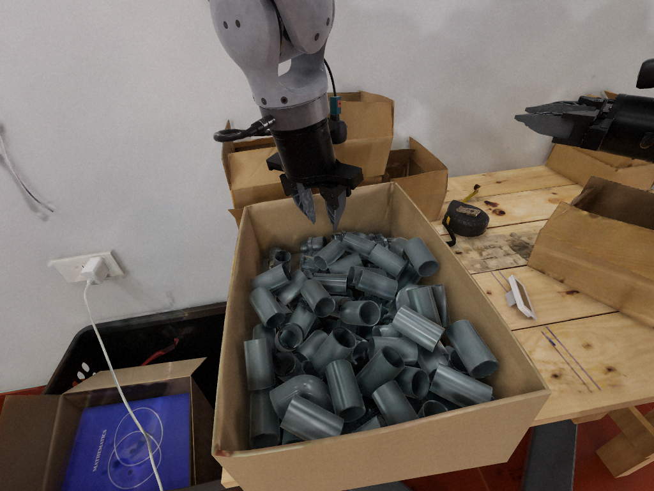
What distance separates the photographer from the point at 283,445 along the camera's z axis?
0.696 ft

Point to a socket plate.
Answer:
(71,265)

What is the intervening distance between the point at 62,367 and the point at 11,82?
64.1cm

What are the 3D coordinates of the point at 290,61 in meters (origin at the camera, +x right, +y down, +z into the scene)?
(-0.068, -0.339, 0.557)

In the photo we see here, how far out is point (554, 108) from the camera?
0.426 metres

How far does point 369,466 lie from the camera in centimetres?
25.3

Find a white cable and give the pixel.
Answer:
(141, 429)

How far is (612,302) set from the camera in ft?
1.381

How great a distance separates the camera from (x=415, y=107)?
0.643m

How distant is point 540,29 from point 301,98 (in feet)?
1.973

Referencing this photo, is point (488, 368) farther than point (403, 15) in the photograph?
No

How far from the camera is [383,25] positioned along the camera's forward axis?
545 mm

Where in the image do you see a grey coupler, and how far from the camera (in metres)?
(333, 252), 0.464 metres

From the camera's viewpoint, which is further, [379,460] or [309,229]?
[309,229]

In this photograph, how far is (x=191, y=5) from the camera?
48.8 centimetres

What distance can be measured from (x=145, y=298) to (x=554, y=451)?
1.125 metres

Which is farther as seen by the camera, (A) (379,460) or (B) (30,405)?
(B) (30,405)

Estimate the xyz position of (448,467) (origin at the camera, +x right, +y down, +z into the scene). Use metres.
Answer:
(0.113, 0.207, 0.282)

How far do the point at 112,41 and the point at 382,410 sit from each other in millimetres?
675

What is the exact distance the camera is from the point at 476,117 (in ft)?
2.229
